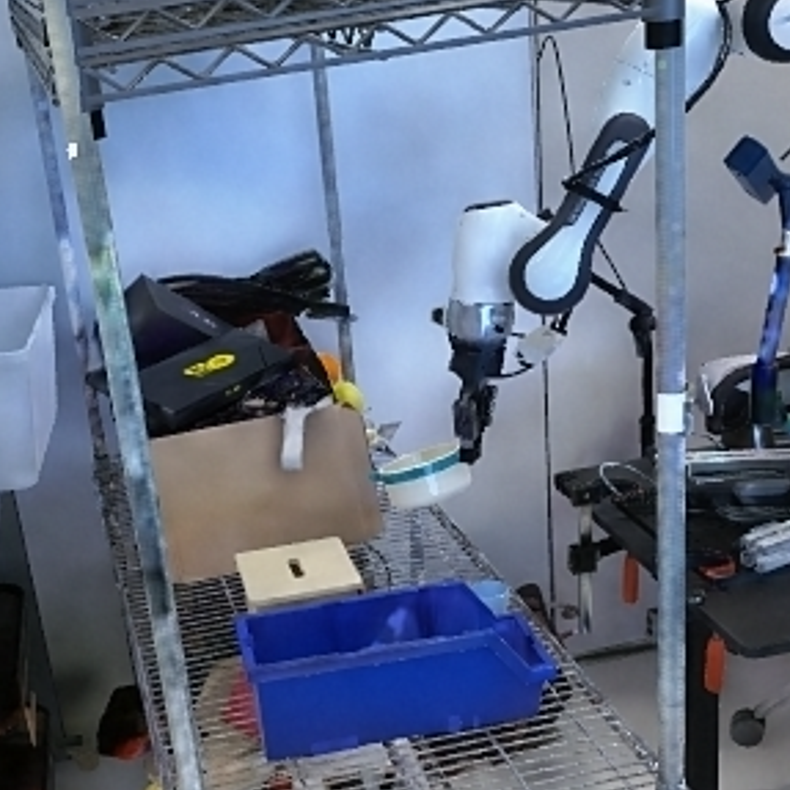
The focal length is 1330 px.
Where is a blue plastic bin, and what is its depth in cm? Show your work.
Position in the image: (428, 653)
Opposite edges: (386, 592), (410, 737)
Size in the image = √((410 - 386)² + (737 - 592)²) = 147 px
Physical size ≈ 17.8 cm
Depth = focal length × physical size / size in the image = 1330 × 17.8 / 147 = 161.0 cm
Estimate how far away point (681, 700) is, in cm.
135.7
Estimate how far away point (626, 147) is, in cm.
155.6
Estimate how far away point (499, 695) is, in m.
1.551
